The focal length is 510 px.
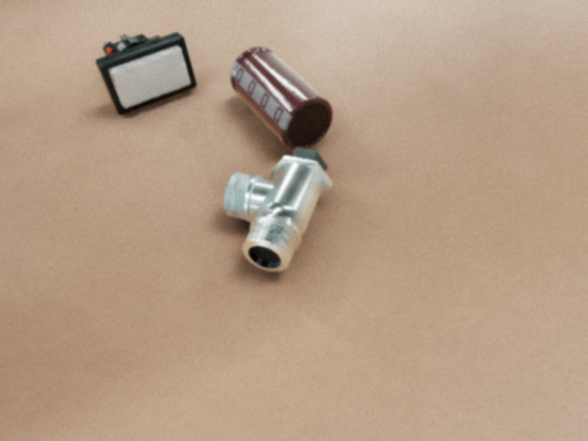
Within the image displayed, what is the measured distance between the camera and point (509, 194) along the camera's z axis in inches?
9.56

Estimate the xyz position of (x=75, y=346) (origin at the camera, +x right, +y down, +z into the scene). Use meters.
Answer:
(-0.086, 0.050, 0.200)

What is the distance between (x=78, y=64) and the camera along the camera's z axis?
0.340 metres

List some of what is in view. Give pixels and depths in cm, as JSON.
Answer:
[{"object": "dark brown cylinder", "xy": [264, 92], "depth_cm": 26.3}, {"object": "silver metal fitting", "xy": [278, 207], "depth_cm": 21.4}]

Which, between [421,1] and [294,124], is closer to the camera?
[294,124]

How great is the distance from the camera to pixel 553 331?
19.6 centimetres

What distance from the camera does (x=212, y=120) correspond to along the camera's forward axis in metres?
0.292

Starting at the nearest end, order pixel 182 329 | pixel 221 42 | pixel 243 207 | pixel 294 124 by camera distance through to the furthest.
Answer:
pixel 182 329, pixel 243 207, pixel 294 124, pixel 221 42

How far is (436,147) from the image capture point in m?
0.267

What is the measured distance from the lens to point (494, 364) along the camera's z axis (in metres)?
0.188

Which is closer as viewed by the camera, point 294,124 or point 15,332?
point 15,332

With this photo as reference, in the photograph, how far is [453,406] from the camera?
17.9 cm

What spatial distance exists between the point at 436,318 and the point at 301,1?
0.896 ft

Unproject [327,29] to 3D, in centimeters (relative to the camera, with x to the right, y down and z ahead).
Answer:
(2.3, -13.1, 35.2)

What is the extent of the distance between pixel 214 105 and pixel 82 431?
0.191 meters

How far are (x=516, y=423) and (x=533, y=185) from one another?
0.118m

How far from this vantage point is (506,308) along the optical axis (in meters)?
0.203

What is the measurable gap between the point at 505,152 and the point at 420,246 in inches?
3.07
